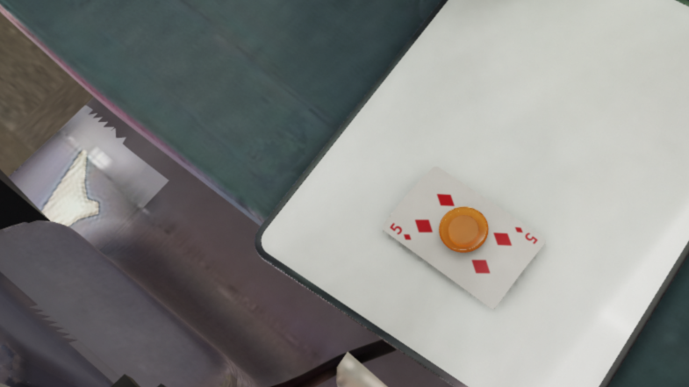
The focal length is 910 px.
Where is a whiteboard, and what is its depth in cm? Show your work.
Pixel: (584, 144)
Endpoints: (389, 64), (685, 261)
Apparent span = sqrt((685 - 389)**2 + (261 - 64)**2) = 356 px
Real span ~ 23.1 cm
Depth = focal length * real span / apparent span = 910 * 23.1 / 356 = 59.0 cm
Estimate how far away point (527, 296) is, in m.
0.545
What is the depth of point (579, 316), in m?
0.537
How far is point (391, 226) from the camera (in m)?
0.564
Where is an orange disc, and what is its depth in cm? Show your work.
Pixel: (467, 221)
Endpoints: (446, 212), (480, 246)
Apparent span = sqrt((480 - 446)**2 + (246 - 212)**2) = 48 px
Real span ~ 3.0 cm
Depth = focal length * real span / apparent span = 910 * 3.0 / 48 = 56.9 cm
